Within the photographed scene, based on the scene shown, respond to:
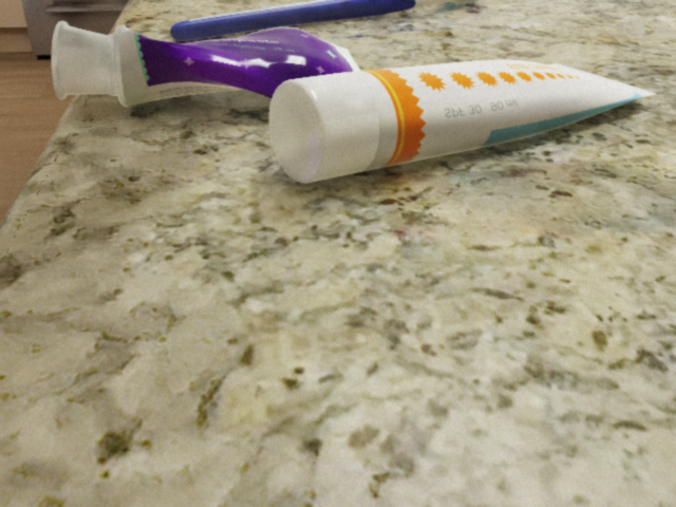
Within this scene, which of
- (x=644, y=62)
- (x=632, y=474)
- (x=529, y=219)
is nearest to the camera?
(x=632, y=474)

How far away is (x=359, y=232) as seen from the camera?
0.772 feet

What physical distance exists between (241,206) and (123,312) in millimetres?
62

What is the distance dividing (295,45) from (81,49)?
0.084 meters

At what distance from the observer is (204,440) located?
16.4cm

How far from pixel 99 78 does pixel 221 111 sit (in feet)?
0.161

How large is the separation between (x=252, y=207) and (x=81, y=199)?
0.057 metres

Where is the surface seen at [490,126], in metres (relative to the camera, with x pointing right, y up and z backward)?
(0.055, 0.046, -0.274)

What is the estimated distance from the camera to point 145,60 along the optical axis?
11.53 inches

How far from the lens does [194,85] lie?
305 mm

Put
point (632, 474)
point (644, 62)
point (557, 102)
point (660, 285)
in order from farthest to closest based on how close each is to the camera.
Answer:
point (644, 62), point (557, 102), point (660, 285), point (632, 474)

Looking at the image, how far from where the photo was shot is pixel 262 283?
0.698 feet

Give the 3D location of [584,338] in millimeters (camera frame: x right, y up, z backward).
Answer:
(62, -21, -193)

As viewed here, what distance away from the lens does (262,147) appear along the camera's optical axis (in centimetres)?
28.7

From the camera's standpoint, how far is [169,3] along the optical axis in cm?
45.4

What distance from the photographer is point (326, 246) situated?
0.229m

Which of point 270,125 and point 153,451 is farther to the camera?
point 270,125

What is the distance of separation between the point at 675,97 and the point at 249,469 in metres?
0.262

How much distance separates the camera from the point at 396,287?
8.31 inches

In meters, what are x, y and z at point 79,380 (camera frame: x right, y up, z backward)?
(-0.061, -0.030, -0.179)

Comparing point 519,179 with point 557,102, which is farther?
point 557,102

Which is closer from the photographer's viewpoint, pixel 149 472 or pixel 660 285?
pixel 149 472

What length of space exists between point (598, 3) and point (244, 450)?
0.390 metres
